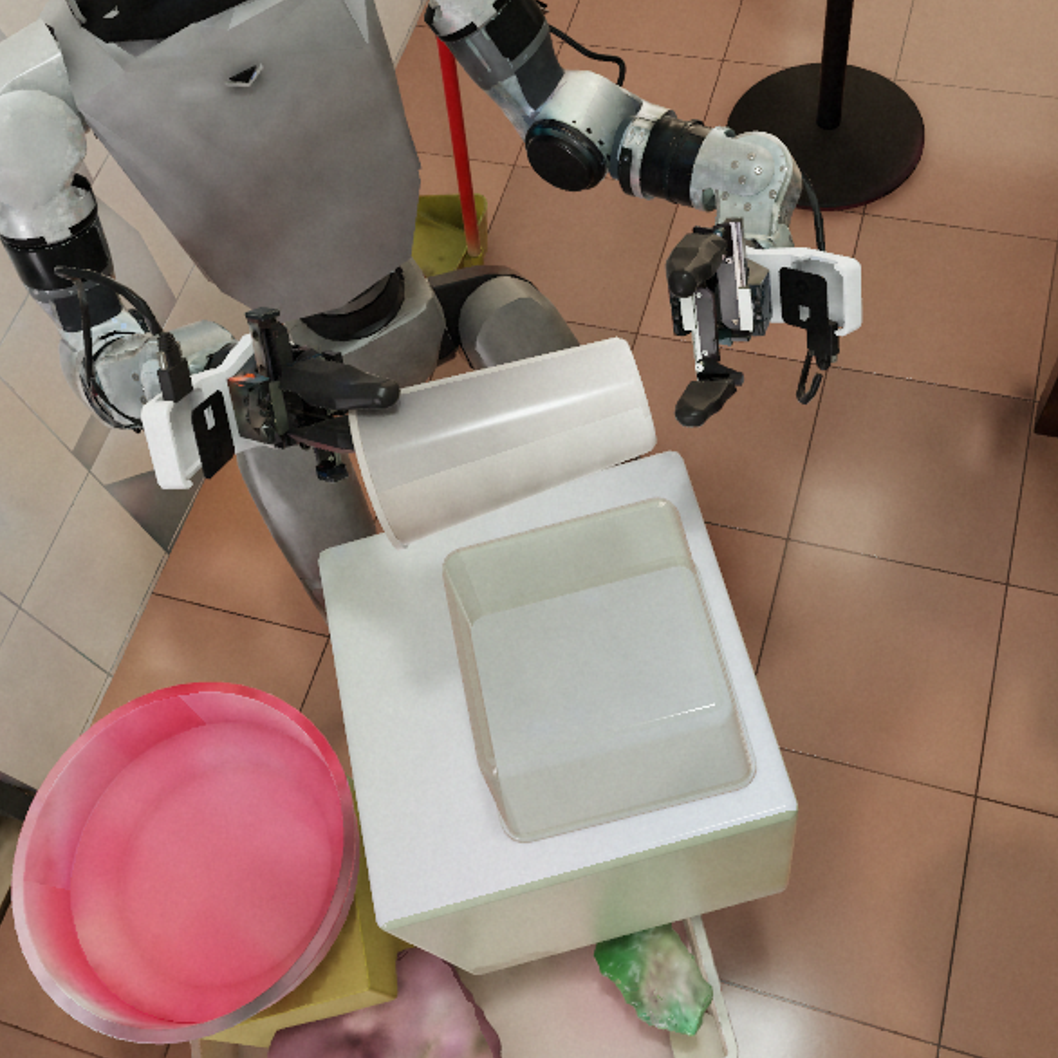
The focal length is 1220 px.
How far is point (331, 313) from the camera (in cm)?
103.4
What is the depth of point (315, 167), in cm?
85.0
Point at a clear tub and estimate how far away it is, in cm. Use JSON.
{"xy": [649, 721], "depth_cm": 71.9}
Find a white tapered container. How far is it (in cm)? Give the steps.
Pixel: (569, 421)
Edges: (364, 484), (639, 375)
Span in the image = sqrt((639 - 364)^2 + (484 - 375)^2) = 296 px
Physical span ≈ 15.3 cm
Depth = focal length * physical span / span in the image = 1220 * 15.3 / 296 = 63.1 cm
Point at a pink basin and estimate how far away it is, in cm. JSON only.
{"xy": [186, 829], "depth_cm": 107.3}
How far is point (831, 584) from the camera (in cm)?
168.9
